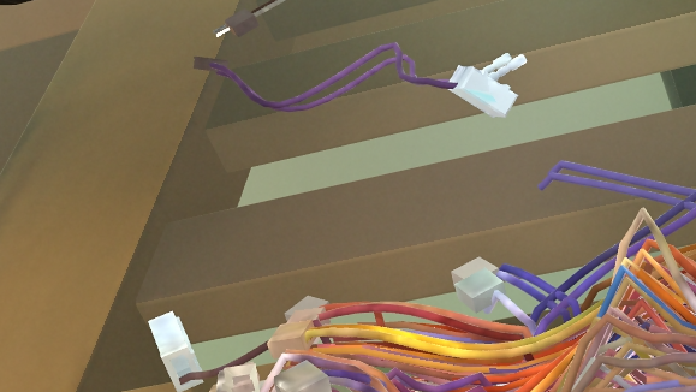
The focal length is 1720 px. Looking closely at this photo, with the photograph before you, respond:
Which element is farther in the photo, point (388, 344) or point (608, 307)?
point (388, 344)

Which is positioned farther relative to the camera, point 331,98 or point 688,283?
point 331,98

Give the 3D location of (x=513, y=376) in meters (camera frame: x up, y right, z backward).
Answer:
(-0.026, 0.024, -0.244)

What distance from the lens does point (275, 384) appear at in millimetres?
234

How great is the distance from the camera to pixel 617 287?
0.230 metres

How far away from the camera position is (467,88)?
0.976ft

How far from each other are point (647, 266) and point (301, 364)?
0.049 meters

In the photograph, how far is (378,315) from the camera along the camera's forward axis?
26.1 cm

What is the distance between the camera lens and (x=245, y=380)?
0.789 feet

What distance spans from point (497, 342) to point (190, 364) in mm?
52

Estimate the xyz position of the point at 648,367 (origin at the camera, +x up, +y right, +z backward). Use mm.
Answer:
(-22, 39, -221)

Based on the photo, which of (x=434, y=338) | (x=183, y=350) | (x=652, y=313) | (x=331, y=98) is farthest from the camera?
(x=331, y=98)

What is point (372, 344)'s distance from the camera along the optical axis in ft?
0.831

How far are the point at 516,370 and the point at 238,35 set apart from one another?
5.86 inches

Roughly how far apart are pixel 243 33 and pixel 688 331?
0.172 metres

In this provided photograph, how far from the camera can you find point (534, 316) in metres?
0.251

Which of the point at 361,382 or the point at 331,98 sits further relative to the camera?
the point at 331,98

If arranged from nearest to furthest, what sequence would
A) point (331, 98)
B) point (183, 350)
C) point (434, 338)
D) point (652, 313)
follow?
point (652, 313) → point (434, 338) → point (183, 350) → point (331, 98)

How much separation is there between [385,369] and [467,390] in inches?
0.54

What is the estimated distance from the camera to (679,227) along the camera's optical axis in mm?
257

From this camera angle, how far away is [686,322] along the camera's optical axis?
224mm

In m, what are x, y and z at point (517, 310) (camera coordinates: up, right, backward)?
(-0.017, 0.025, -0.253)
